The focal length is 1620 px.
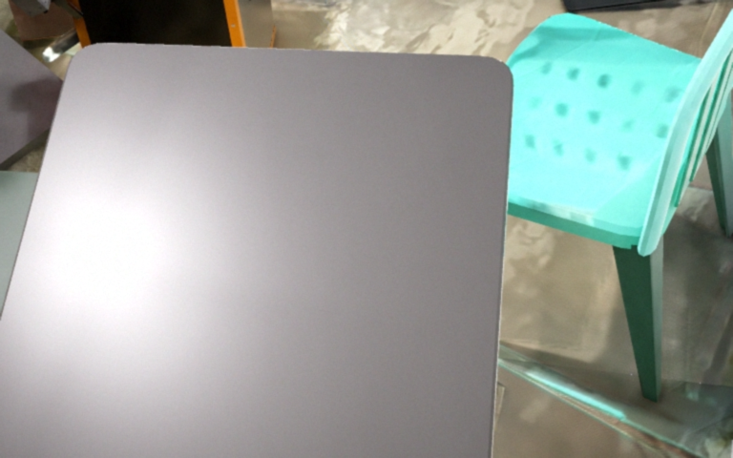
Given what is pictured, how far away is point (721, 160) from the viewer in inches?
106.66

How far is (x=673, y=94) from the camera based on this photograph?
8.440ft

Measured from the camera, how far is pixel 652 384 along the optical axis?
269.8 centimetres

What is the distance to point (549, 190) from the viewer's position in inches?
97.50

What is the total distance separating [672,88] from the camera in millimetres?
2580

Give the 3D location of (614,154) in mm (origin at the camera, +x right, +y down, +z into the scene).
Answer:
(384, -116, 2516)

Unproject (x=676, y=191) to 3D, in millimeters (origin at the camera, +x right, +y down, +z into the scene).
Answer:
(472, -57, 2469)

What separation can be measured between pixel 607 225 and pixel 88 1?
3.491 ft

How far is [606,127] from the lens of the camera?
255.0 cm

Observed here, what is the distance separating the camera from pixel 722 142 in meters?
2.675

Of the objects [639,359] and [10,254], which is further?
[639,359]

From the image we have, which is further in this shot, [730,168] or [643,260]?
[730,168]

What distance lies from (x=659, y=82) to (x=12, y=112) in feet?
4.239

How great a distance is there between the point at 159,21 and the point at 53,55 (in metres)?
0.222

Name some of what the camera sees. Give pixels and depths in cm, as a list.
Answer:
- green plastic chair (643,115): 255.7 cm

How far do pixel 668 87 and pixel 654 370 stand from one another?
46.7 cm

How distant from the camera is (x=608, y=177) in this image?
248.7 cm
